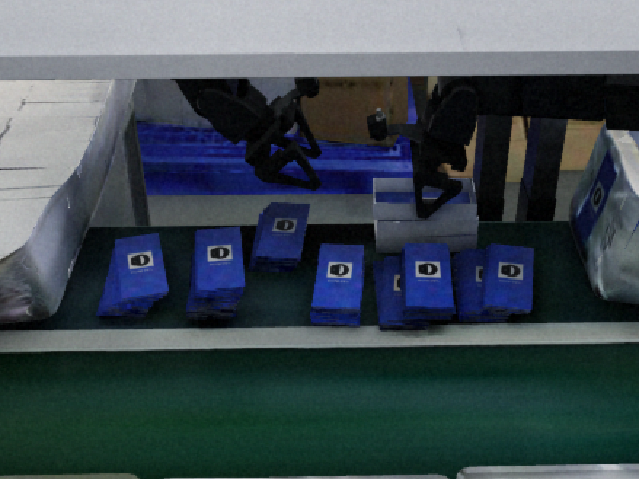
Estimate how far the white tray at (393, 182) lies from the spot at pixel (156, 178) in the physical scene. (in centimetres) Format: JSON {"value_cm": 154.5}
Determine whether the spot at pixel (156, 178) is positioned farther from the camera than the white tray at (393, 182). Format: JSON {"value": true}
Measure how far the spot at pixel (118, 459) and the spot at pixel (457, 364) are from each other. (in centimetres) Format: JSON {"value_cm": 41.3}
what is distance between the spot at pixel (296, 195) and the spot at pixel (546, 398)
(in centimetres) Format: JSON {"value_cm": 176.1}
Is the gap between the camera and the spot at pixel (6, 361) smaller than 70 cm? Format: JSON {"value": false}
What's the distance from my viewpoint to the spot at pixel (296, 195)? (in centimetres) Format: JSON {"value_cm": 273.5}
Distance, the spot at pixel (283, 395) to the spot at pixel (6, 361)? (in centimetres) Format: JSON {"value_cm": 34.9}
Estimate depth: the spot at pixel (118, 459). (in centimetres) Format: JSON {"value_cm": 97.7}
